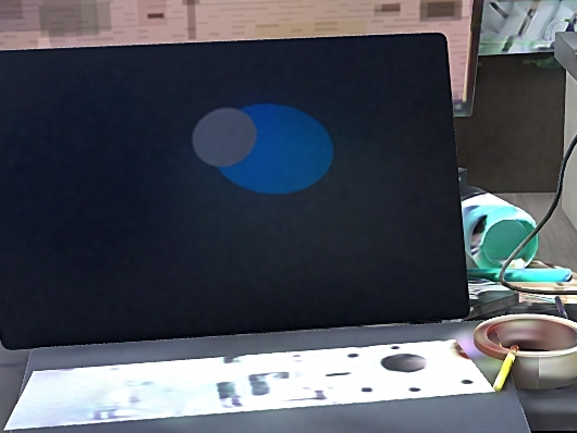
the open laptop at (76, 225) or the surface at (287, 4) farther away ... The surface at (287, 4).
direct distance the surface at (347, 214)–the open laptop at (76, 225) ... 0.23 m.
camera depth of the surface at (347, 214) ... 1.27 m.
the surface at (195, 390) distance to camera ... 1.15 m.
